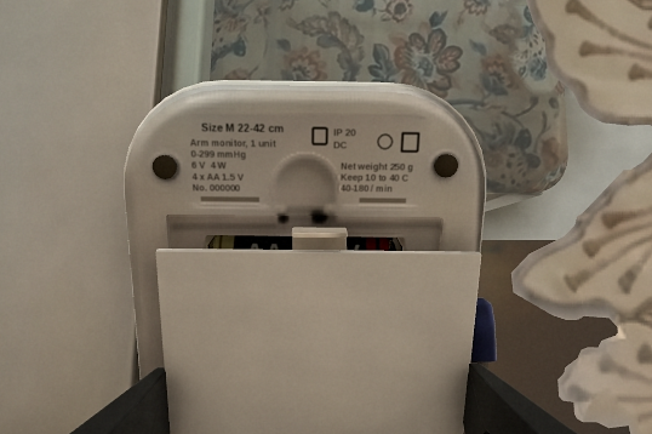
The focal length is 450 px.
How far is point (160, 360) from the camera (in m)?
0.128
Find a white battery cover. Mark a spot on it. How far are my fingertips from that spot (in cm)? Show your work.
Where the fingertips would meet: at (316, 387), depth ≈ 11.1 cm
White battery cover: at (299, 370), depth ≈ 10.6 cm
Ahead = object depth − fingertip depth = 10.6 − 11.1 = -0.5 cm
Right of the fingertips ≈ -0.4 cm
Down from the fingertips ≈ -0.6 cm
Total distance = √(ahead² + right² + down²) = √((-0.5)² + (-0.4)² + (-0.6)²) = 0.9 cm
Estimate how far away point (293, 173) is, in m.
0.116
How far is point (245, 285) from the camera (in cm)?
10.1
